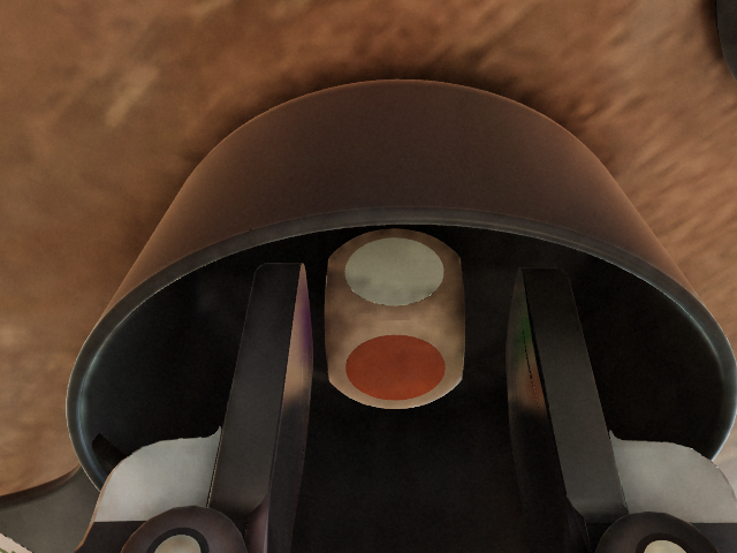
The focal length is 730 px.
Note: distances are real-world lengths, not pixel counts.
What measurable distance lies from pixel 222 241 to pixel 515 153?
34mm

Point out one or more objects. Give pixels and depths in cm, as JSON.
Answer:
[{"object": "wooden colour die", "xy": [408, 332], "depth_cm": 10.4}]

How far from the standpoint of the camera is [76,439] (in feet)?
0.309

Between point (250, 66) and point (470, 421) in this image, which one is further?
point (470, 421)

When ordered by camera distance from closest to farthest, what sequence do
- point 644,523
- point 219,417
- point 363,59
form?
point 644,523 → point 363,59 → point 219,417

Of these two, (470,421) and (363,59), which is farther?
(470,421)

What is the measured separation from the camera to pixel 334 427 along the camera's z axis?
14.2cm

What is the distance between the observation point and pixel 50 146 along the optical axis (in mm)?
113

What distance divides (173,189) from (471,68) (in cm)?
5.1

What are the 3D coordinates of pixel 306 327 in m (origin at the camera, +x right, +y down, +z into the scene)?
(-0.009, 0.007, 0.105)

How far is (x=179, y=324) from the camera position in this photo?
0.404ft

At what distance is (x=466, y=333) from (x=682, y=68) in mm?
59

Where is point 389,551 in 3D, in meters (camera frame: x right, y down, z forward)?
(0.004, 0.048, 0.127)

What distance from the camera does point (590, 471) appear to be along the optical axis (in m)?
0.075

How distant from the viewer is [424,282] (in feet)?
0.352

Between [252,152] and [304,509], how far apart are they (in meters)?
0.070

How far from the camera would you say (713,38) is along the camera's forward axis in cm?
9.8

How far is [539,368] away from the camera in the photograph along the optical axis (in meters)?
0.085
